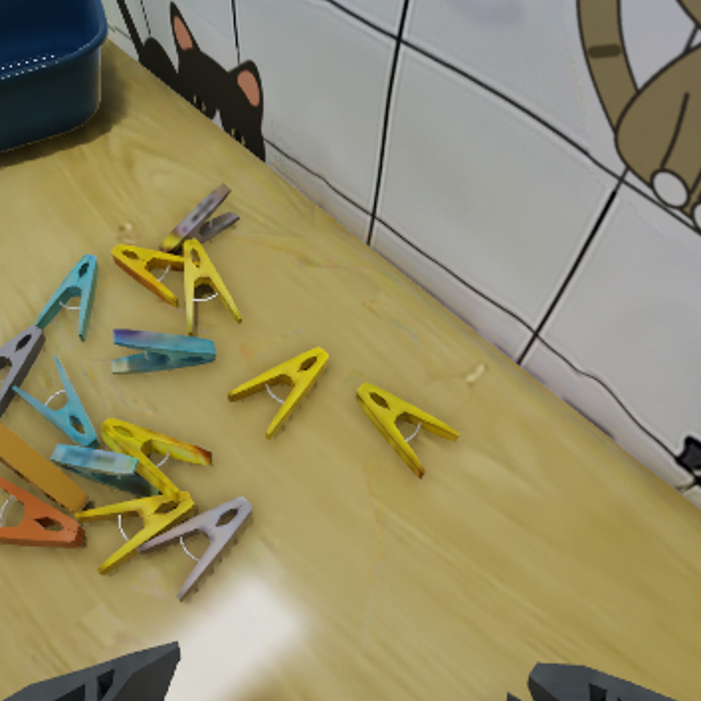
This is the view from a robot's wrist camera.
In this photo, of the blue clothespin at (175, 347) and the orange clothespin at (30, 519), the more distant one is the blue clothespin.
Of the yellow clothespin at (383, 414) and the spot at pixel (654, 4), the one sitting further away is the yellow clothespin at (383, 414).
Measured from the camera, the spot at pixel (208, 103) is 17.0 inches away.
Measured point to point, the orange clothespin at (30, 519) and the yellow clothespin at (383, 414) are 7.0 inches apart.
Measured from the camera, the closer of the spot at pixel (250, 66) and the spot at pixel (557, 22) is the spot at pixel (557, 22).
